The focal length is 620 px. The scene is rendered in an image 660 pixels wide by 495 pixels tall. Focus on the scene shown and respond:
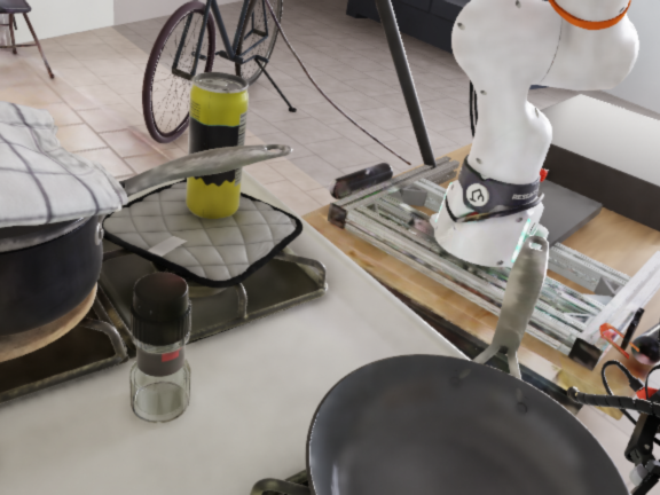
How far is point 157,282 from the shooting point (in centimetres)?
44.4

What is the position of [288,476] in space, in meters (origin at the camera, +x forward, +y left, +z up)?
(0.465, 0.031, -0.171)

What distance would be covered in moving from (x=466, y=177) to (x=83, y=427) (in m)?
0.682

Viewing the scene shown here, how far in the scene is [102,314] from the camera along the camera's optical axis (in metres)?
0.568

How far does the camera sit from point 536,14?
0.823m

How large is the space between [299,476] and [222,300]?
0.784ft

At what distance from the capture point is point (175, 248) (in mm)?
610

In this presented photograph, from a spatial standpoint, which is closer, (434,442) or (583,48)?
(434,442)

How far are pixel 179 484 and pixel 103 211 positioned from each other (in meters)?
0.210

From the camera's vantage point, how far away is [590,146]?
56.29 inches

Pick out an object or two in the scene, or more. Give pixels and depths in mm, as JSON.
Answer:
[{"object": "grey potholder", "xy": [151, 218], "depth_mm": 648}, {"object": "clear grinder", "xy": [160, 387], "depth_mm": 466}]

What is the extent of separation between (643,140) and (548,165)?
0.290m

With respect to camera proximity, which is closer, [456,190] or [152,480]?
[152,480]

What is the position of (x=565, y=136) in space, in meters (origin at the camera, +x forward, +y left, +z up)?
(1.458, -0.549, 0.258)

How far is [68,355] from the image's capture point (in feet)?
1.787

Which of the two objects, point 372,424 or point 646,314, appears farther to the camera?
point 646,314

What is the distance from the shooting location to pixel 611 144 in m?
1.457

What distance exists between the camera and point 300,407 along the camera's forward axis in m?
0.524
